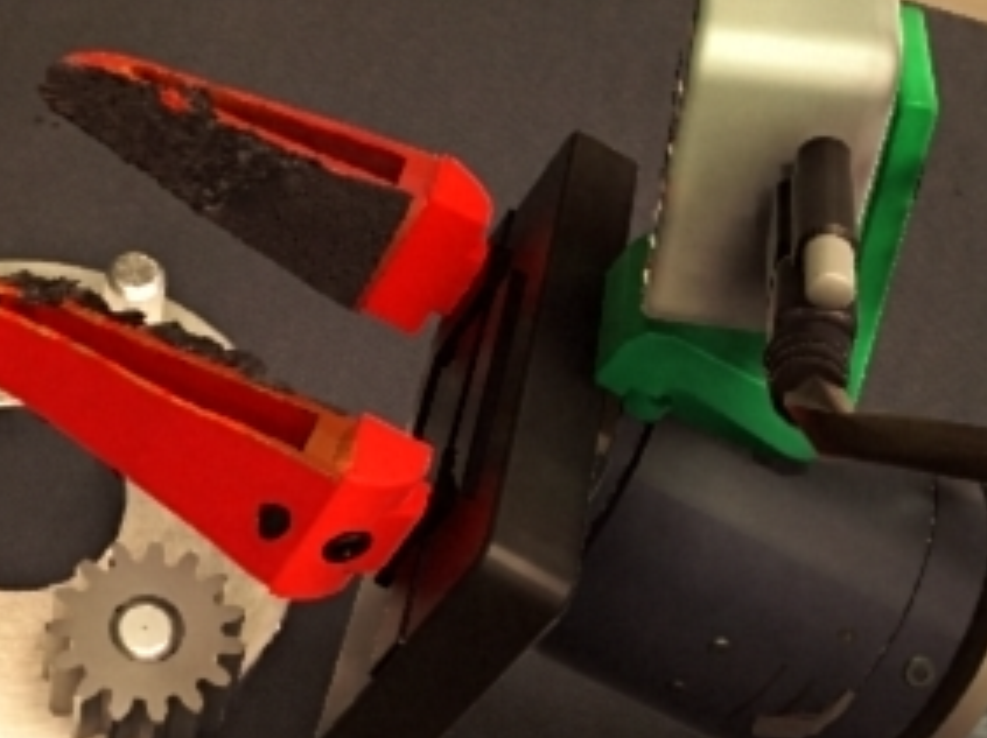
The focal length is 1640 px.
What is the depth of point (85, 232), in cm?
43.8
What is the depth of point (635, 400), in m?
0.228
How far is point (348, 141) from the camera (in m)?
0.275
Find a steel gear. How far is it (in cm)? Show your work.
Position in the image: (68, 652)
Opposite edges: (42, 652), (245, 652)
Size in pixels = 245 - 42 = 203 px
Actual size ≈ 4.3 cm
Depth = focal length · actual size / size in pixels = 1640 · 4.3 / 203 = 34.7 cm
